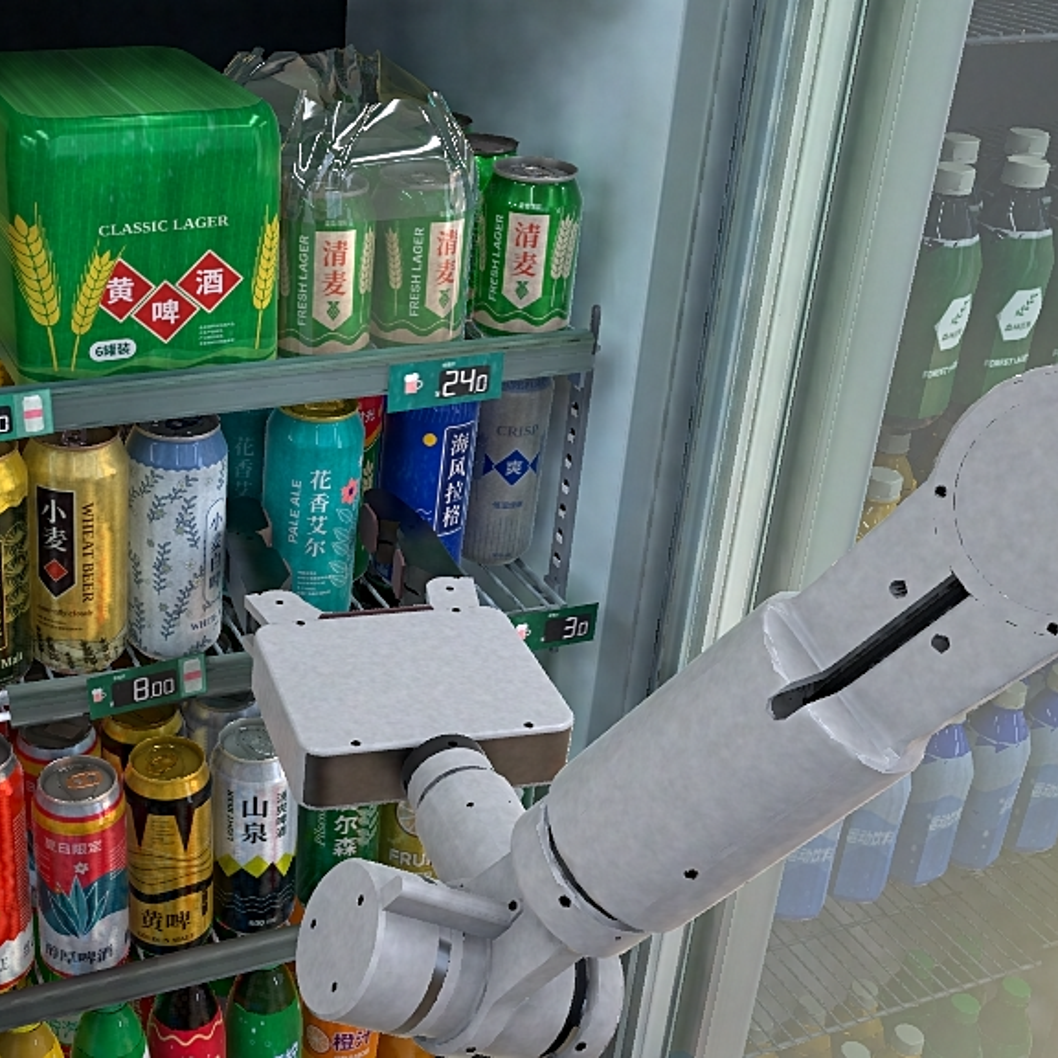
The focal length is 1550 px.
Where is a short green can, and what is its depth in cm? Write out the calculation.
Position in the image: (520, 223)
Edge pixels: (477, 244), (576, 252)
Size in the image = sqrt((576 - 477)^2 + (252 - 244)^2) = 99 px
Real size ≈ 6.4 cm
Distance from the camera = focal length * real size / size in the image = 1550 * 6.4 / 99 = 100.2 cm
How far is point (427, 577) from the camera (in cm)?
97.1
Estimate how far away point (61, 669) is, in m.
1.01
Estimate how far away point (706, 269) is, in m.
0.98
